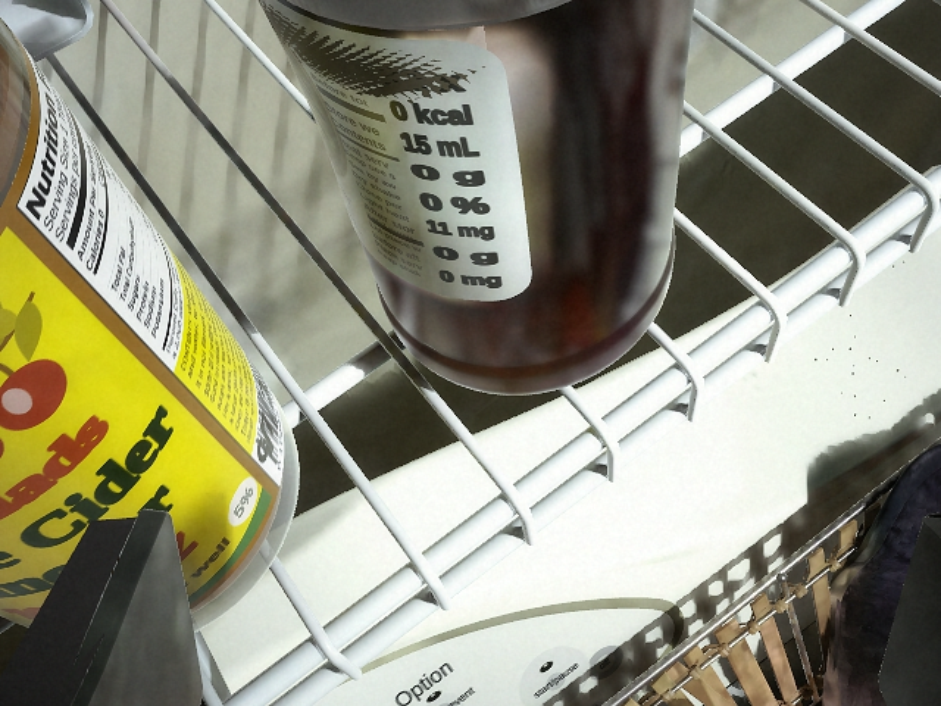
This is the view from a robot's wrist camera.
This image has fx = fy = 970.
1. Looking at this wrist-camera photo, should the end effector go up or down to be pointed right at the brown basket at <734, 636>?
Down
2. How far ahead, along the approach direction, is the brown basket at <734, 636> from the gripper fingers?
9.2 in
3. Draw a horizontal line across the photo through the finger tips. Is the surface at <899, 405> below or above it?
Above
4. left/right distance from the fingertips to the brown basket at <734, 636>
4.1 in right
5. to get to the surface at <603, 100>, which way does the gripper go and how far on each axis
0.5 in right / 1.0 in up / 2.8 in forward
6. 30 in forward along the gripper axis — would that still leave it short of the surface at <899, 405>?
No
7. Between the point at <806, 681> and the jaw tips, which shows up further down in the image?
The point at <806, 681>
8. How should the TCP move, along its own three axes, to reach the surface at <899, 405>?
7.7 in right / 6.9 in down / 12.8 in forward
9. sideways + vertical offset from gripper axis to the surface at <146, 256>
2.2 in left / 0.2 in up
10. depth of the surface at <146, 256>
5.8 in
